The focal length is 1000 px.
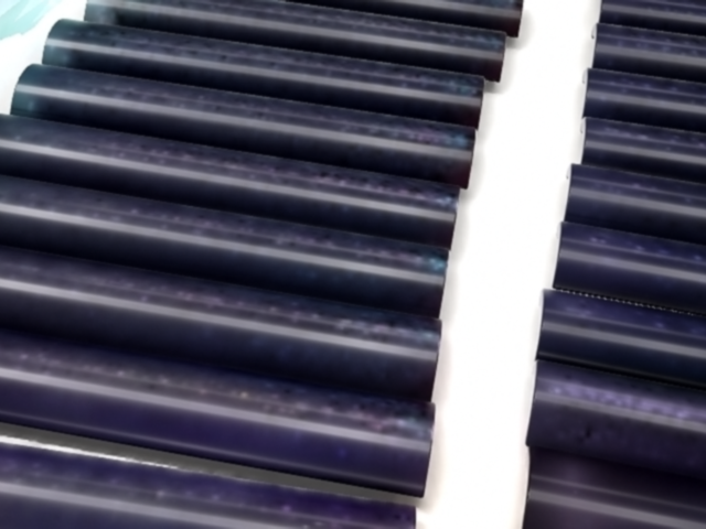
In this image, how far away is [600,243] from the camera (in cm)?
24.8

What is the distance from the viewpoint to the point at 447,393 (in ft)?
0.756

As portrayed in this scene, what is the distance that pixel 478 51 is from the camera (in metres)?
0.298

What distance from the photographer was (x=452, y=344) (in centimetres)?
24.0

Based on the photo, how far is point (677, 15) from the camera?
0.315 m

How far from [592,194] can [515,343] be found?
4.8 centimetres

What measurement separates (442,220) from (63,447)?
0.347 feet

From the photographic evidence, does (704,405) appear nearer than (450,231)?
Yes

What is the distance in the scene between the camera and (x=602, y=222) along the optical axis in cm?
25.9

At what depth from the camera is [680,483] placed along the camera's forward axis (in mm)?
209

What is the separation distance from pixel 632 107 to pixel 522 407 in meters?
0.105

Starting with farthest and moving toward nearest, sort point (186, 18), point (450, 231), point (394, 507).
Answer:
point (186, 18) → point (450, 231) → point (394, 507)

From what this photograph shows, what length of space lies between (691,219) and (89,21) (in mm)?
185

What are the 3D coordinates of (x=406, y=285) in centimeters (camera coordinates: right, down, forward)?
(1.3, 0.5, 23.9)

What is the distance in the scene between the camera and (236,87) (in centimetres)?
28.7

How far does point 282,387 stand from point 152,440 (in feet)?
0.098

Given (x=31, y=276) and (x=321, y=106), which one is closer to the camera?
(x=31, y=276)

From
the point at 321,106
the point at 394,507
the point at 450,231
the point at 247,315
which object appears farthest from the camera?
the point at 321,106

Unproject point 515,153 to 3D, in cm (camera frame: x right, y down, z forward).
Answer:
(4.6, -3.1, 28.4)

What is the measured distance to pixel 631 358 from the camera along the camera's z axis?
229 millimetres

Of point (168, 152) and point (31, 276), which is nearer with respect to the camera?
point (31, 276)

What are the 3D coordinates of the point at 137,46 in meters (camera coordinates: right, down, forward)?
(-0.063, -0.063, 0.291)

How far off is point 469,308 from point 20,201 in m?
0.115
